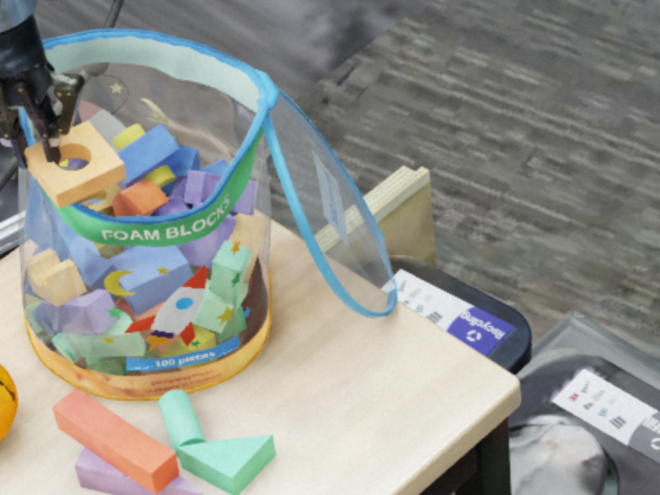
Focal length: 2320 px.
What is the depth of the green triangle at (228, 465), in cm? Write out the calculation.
Physical size ≈ 6.1 cm
Edge pixels: (225, 439), (232, 494)
Apparent size = √((232 − 225)² + (494 − 439)²) = 55 px
Depth = focal length × physical size / apparent size = 2320 × 6.1 / 55 = 257.3 cm
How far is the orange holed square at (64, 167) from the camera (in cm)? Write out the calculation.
Physical size ≈ 8.0 cm
Edge pixels: (37, 180), (110, 148)
Apparent size = √((110 − 37)² + (180 − 148)²) = 80 px
Depth = focal length × physical size / apparent size = 2320 × 8.0 / 80 = 232.0 cm
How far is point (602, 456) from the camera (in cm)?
311.6
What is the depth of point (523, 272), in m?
4.04
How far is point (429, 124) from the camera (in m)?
4.28
